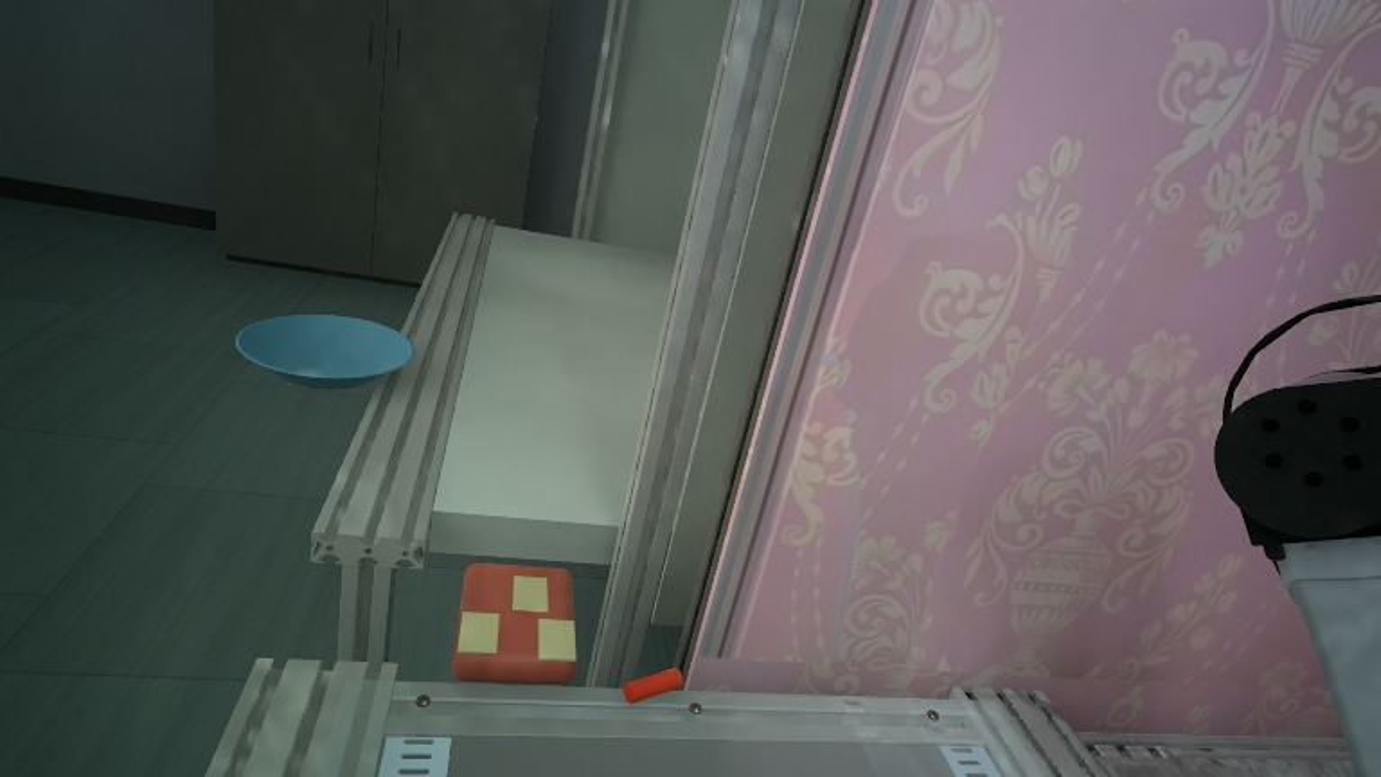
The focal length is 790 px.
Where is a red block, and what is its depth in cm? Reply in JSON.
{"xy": [495, 616], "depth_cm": 56.8}
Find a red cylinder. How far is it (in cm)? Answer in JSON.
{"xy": [659, 682], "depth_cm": 55.8}
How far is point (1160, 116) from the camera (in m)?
0.483
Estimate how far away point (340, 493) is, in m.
0.706
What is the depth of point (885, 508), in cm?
56.7
